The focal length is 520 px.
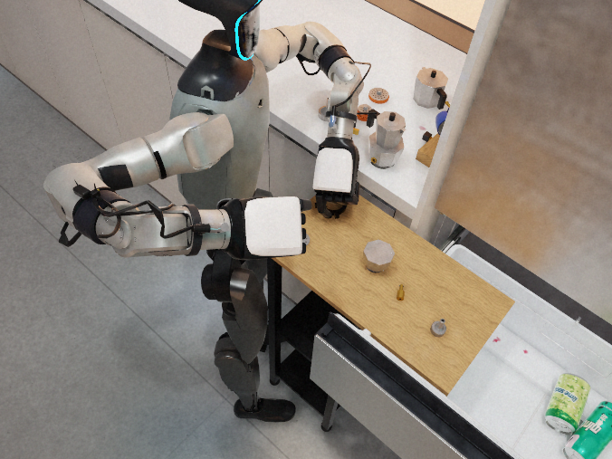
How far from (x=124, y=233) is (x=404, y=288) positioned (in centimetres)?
59.5

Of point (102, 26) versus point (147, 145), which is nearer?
point (147, 145)

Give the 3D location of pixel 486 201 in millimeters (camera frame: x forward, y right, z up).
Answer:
(1002, 354, 55)

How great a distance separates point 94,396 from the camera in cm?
168.7

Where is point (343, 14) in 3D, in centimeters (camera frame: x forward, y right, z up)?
(155.7, 11.4, 64.0)

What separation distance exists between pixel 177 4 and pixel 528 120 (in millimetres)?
1105

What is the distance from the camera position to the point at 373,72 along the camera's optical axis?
138.8 centimetres

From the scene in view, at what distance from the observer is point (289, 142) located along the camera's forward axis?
1.311 meters

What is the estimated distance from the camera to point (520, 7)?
743 mm

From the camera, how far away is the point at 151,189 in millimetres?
2221

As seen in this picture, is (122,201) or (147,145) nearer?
(122,201)

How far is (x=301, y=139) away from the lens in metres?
1.248

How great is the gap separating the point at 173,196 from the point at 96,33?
628mm

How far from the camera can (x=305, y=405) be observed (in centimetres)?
169.1

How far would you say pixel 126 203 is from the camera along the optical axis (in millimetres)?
685

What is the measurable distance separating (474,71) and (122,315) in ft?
4.859
